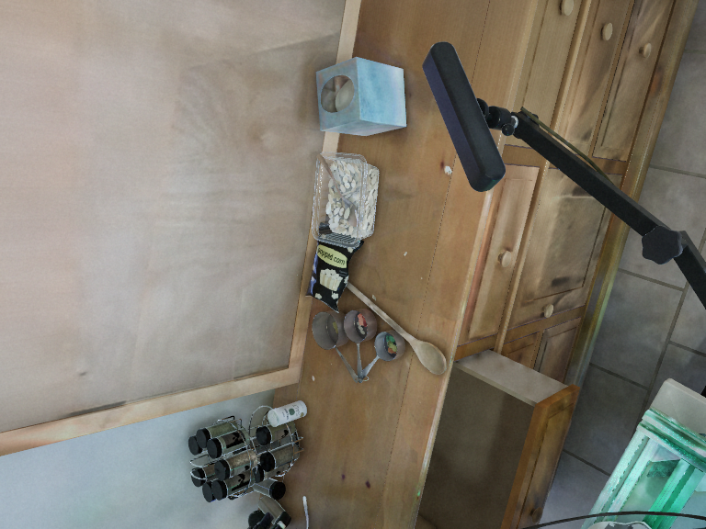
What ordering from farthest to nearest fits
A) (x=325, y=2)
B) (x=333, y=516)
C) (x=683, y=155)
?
(x=683, y=155)
(x=333, y=516)
(x=325, y=2)

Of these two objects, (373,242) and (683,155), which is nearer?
(373,242)

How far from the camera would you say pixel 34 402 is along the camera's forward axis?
100.1cm

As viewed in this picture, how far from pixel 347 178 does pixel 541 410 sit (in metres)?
0.597

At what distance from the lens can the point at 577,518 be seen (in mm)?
908

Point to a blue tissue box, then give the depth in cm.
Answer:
[354, 83], 103.8 cm

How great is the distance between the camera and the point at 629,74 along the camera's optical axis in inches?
55.09

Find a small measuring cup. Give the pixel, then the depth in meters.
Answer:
(398,338), 1.159 meters

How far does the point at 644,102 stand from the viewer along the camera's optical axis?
1.543 meters

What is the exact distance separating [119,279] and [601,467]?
154.0 cm

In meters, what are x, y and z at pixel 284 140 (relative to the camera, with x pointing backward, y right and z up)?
(-1.163, -0.138, 0.250)

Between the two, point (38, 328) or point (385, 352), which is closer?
point (38, 328)

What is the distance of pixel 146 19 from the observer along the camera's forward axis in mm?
918

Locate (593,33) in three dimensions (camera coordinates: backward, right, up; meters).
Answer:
(-1.204, 0.503, 0.483)

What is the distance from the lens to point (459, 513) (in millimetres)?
1429

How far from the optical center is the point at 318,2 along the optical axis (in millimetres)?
1111

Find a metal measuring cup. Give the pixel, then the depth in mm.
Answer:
(324,319), 1315 mm

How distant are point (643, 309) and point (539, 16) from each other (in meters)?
0.994

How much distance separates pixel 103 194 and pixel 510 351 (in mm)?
974

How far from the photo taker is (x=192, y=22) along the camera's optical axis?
0.967 metres
